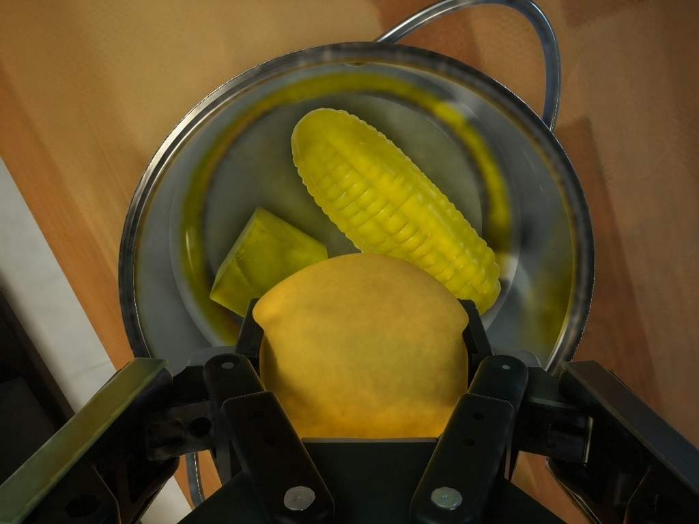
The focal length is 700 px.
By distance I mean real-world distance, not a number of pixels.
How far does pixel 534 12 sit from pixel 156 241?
129mm

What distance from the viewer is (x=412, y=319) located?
0.183 m

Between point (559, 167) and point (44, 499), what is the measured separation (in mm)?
149

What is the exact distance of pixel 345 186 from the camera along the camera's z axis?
0.218 m

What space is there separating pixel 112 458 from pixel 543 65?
190mm

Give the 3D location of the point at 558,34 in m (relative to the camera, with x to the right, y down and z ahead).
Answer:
(0.073, -0.079, 0.243)

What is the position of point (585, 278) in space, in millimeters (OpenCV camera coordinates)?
(69, 5, 205)

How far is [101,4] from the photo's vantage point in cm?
22.9

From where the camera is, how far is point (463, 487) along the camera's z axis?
124 mm

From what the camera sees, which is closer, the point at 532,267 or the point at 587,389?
the point at 587,389

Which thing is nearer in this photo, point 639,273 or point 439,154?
point 439,154

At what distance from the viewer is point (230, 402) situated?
0.148 meters

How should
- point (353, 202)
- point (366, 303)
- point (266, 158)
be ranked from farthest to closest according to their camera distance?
point (266, 158) > point (353, 202) > point (366, 303)

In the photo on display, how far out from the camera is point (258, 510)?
0.415 ft

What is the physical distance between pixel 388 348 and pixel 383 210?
0.056m

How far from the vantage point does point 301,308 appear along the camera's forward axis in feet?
0.612

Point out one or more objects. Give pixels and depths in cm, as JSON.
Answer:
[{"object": "yellow corn", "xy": [450, 250], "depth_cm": 22.8}]

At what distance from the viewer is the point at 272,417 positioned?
0.472 ft
